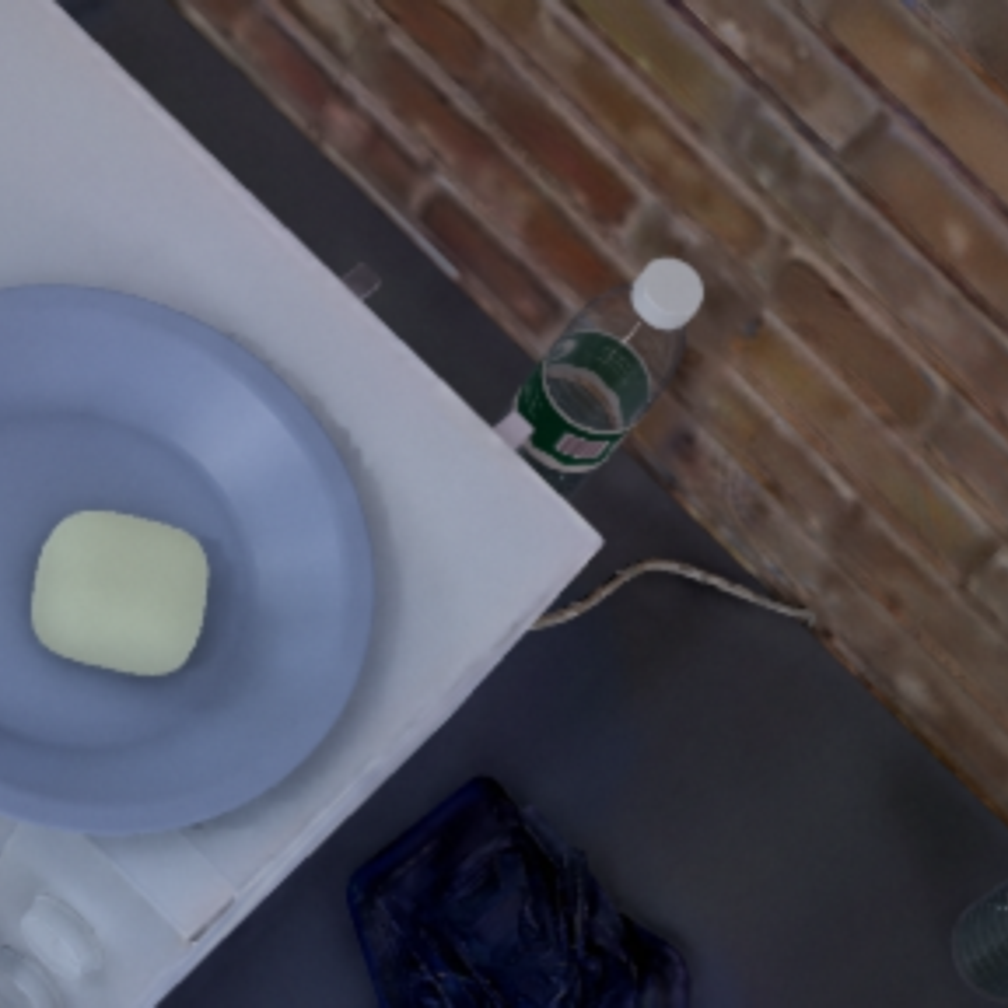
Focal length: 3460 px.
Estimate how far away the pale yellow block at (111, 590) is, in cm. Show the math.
Actual size ~ 7.6 cm
Edge pixels: (35, 573), (202, 610)
Apparent size = sqrt((202 - 35)**2 + (610 - 573)**2) = 171 px
Distance from the camera = focal length * actual size / apparent size = 3460 * 7.6 / 171 = 153.8 cm
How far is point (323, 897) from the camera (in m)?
1.826
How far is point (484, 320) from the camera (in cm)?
200.7
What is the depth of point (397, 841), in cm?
184.8
